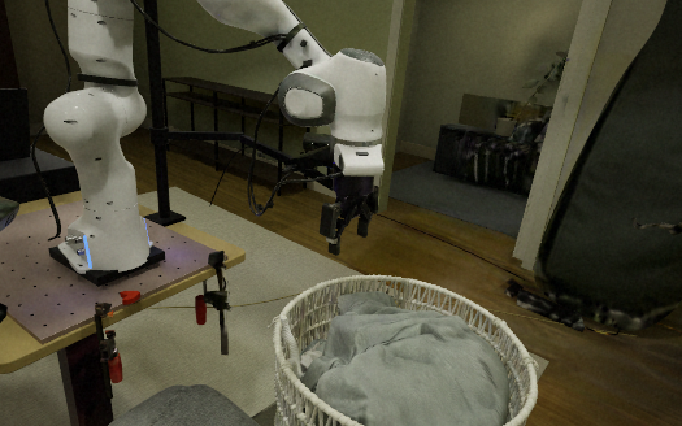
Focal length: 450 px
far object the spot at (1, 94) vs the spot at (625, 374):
spot at (625, 374)
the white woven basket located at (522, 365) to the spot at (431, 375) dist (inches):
8.8
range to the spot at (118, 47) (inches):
32.7
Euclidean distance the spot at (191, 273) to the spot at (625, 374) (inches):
78.5
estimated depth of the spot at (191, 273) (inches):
41.7
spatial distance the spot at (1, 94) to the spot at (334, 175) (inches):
48.3
